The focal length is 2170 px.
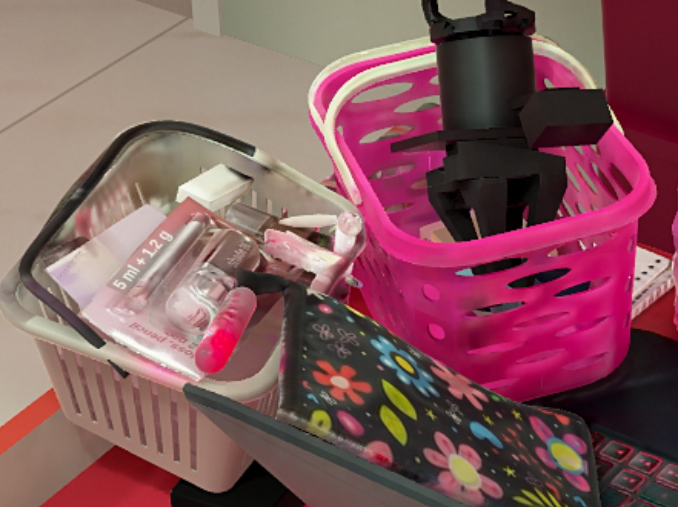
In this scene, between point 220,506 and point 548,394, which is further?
point 548,394

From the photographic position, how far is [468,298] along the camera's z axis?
121.4cm

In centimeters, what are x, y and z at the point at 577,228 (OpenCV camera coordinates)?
(13.2, -1.4, 119.9)

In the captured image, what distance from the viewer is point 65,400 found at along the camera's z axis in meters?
1.200

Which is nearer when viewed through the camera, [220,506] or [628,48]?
[220,506]

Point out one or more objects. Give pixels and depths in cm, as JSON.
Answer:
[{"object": "basket", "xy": [54, 228], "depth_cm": 117.8}]

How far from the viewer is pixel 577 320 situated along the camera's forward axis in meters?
1.246

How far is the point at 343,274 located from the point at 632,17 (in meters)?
1.672

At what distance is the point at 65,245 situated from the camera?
1196mm

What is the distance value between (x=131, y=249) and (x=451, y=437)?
210 mm

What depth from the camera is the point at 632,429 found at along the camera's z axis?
1.252 meters

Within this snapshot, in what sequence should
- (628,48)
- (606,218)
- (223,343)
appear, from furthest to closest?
(628,48) > (606,218) > (223,343)

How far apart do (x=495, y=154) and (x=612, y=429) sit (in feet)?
0.571

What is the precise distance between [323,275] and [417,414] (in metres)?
0.113

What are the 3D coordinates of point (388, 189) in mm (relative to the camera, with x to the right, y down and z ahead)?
(32, -42, 1414)

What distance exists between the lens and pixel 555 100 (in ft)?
3.857

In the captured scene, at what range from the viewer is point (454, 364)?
124.6cm

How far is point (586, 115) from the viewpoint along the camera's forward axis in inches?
46.36
